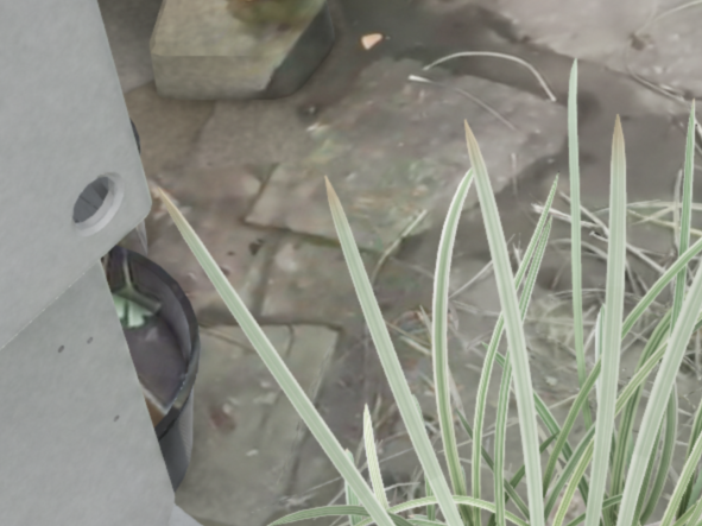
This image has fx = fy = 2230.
How far is the striped grass plant at x=438, y=308 to the spot at x=643, y=44? Answer in a sentence.

I'd say 1.29 m.

camera to the striped grass plant at x=438, y=308 distance pls
Answer in a sentence.

That's 1.38 m.

does the spot at x=545, y=151 sit closer to the lens than the spot at x=182, y=404 does
Return a boolean.

False

how far is it the spot at x=118, y=32 to the spot at x=541, y=5
Tell me briefly.

Straight line: 0.51 m.

Camera-to-spot at x=315, y=71 range? Answer in a sentence.

I'd estimate 2.63 m.

